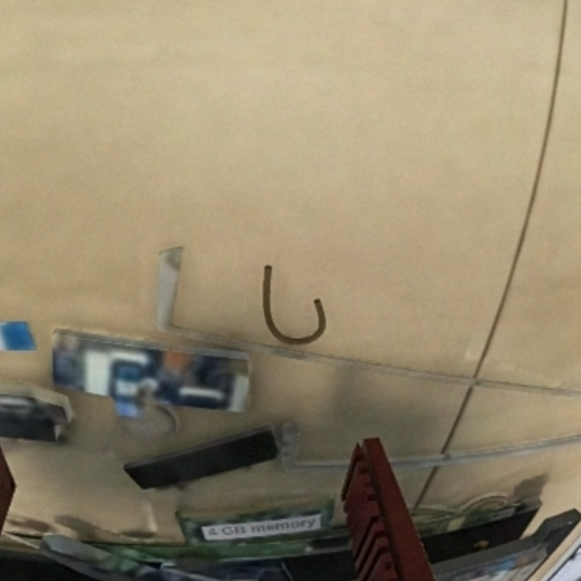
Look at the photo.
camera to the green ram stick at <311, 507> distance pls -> 20.9 centimeters
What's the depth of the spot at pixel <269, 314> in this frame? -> 15.3 centimeters
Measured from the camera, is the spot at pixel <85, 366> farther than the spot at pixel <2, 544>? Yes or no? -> no
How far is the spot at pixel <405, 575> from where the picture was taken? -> 9.0 centimeters
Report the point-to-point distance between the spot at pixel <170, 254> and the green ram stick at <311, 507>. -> 13.4 centimeters
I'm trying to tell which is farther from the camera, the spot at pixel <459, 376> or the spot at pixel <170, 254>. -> the spot at pixel <459, 376>
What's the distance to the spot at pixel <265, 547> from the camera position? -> 22.0 centimeters
